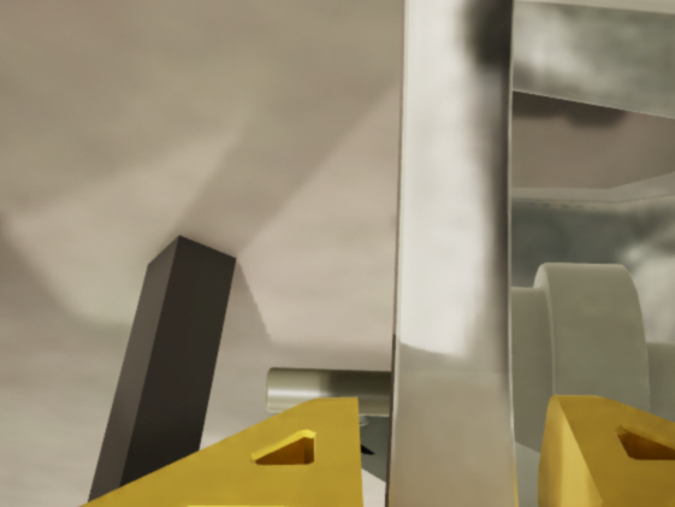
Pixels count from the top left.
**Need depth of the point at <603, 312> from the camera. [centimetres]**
18.4

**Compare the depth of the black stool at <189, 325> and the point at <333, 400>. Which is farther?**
black stool at <189, 325>

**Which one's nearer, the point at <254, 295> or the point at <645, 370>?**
point at <645, 370>

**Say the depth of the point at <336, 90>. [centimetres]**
31.0

